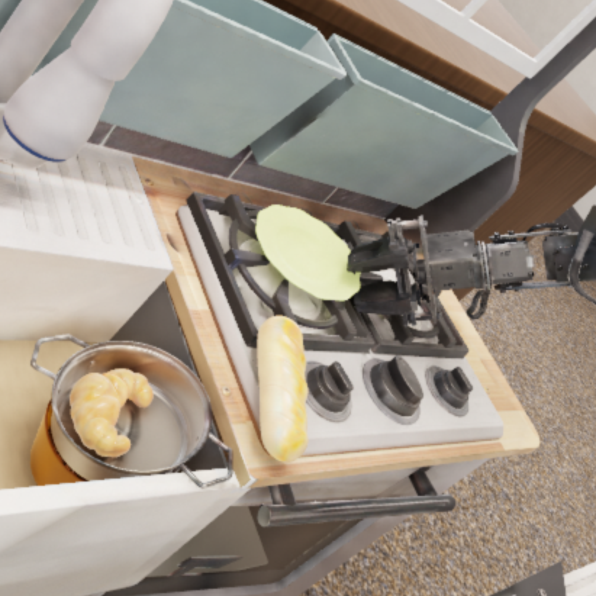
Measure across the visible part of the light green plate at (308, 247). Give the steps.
Actual size ≈ 9.8 cm
Opposite edges: (263, 208), (350, 295)
Apparent size = sqrt((350 - 263)^2 + (295 - 208)^2) = 123 px
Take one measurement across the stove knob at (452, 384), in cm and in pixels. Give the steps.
Actual size ≈ 3.4 cm
Opposite edges: (443, 369), (465, 405)
Apparent size = sqrt((465 - 443)^2 + (405 - 369)^2) = 42 px
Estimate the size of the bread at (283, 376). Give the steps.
Actual size ≈ 9.8 cm
Opposite edges: (281, 316), (286, 462)
Apparent size = sqrt((286 - 281)^2 + (462 - 316)^2) = 146 px
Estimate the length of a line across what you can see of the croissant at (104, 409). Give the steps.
Actual size ≈ 5.7 cm
Opposite edges: (87, 447), (124, 368)
Apparent size = sqrt((124 - 87)^2 + (447 - 368)^2) = 87 px
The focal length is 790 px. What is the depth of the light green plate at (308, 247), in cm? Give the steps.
Depth = focal length * actual size / apparent size = 790 * 9.8 / 123 = 62.9 cm
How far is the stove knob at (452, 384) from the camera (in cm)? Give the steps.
Depth = focal length * actual size / apparent size = 790 * 3.4 / 42 = 64.0 cm
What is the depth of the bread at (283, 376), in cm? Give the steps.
Depth = focal length * actual size / apparent size = 790 * 9.8 / 146 = 53.0 cm
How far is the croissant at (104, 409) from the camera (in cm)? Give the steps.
Depth = focal length * actual size / apparent size = 790 * 5.7 / 87 = 51.8 cm
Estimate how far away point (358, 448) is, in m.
0.56
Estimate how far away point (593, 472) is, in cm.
200.8
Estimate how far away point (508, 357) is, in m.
2.14
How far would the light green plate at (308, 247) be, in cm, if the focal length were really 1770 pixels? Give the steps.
Depth = focal length * actual size / apparent size = 1770 * 9.8 / 123 = 141.0 cm
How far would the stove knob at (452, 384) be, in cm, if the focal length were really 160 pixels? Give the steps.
Depth = focal length * actual size / apparent size = 160 * 3.4 / 42 = 13.0 cm
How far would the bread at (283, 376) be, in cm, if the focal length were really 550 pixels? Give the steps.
Depth = focal length * actual size / apparent size = 550 * 9.8 / 146 = 36.9 cm
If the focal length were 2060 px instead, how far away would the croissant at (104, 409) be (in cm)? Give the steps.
Depth = focal length * actual size / apparent size = 2060 * 5.7 / 87 = 135.0 cm
